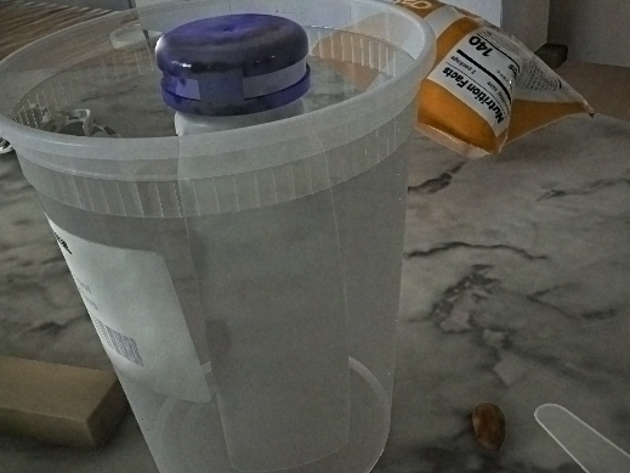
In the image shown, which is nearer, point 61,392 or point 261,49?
point 261,49

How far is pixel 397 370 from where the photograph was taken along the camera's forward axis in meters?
0.282

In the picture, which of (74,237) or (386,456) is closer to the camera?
(74,237)

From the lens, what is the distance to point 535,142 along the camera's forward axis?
0.440 meters

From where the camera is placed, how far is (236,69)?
0.175m

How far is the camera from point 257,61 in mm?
176

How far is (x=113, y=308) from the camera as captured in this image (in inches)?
7.24

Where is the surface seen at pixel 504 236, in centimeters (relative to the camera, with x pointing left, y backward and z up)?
(-9.2, -35.6, 0.0)

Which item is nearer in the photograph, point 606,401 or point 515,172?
point 606,401

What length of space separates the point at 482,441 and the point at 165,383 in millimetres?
111

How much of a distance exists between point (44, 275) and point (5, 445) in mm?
113

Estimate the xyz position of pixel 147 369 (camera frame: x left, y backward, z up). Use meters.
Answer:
(0.044, -0.194, -0.035)

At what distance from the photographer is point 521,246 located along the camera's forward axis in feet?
1.140

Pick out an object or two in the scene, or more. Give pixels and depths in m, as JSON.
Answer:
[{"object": "wooden block", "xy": [37, 403], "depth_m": 0.261}, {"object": "almond", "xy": [495, 422], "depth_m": 0.245}, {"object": "plastic container", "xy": [268, 355], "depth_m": 0.184}]

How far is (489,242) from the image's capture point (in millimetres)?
353

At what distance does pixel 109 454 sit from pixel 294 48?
0.161 m

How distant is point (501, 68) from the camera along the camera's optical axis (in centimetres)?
36.5

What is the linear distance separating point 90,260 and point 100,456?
4.37 inches
